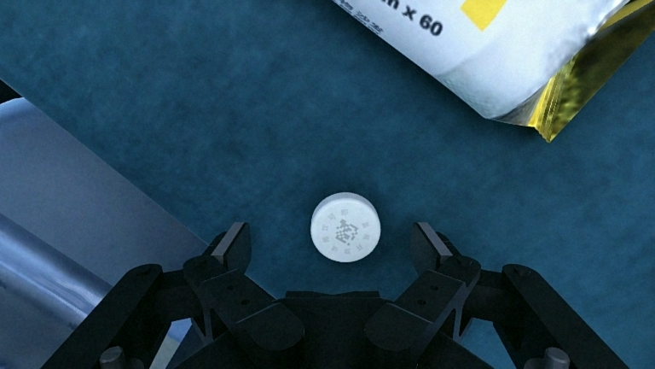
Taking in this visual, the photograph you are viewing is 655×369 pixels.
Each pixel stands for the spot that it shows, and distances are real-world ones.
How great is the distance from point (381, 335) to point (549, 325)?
5.1cm

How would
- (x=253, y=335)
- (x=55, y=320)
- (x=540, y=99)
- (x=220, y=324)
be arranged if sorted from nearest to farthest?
(x=253, y=335), (x=220, y=324), (x=540, y=99), (x=55, y=320)

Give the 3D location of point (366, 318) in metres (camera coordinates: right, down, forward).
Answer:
(0.011, 0.039, 0.090)

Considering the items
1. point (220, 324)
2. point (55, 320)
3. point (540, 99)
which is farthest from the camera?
point (55, 320)

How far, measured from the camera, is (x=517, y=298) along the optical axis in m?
0.102

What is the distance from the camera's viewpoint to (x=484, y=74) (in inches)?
4.71

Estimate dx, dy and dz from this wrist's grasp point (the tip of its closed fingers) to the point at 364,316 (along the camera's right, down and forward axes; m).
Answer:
(0.009, 0.011, -0.079)

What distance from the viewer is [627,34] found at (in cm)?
13.8

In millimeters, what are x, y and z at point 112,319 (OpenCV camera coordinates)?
(-61, 38, 88)

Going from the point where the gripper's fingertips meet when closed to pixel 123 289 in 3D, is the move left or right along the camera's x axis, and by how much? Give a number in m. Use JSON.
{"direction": "left", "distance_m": 0.069}

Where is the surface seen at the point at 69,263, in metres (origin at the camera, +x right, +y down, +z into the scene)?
(-0.216, 0.066, 0.260)

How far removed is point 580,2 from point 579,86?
4.9cm

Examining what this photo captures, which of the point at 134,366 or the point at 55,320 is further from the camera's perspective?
the point at 55,320

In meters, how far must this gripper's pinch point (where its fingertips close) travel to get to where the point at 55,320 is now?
0.246

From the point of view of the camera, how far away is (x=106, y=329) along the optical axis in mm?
84

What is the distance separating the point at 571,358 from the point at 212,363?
87 mm

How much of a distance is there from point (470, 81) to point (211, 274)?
12.3cm

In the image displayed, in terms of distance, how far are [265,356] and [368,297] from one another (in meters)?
0.041

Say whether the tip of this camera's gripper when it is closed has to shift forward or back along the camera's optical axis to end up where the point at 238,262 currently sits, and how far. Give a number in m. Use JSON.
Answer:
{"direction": "back", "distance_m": 0.028}

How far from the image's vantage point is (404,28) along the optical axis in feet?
0.395

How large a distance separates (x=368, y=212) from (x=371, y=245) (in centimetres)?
2.0

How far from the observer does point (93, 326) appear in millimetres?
85

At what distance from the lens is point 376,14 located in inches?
4.81

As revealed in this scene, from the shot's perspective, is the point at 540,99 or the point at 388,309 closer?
the point at 388,309

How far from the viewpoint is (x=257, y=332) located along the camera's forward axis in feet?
0.240

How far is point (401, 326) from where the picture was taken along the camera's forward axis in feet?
0.246
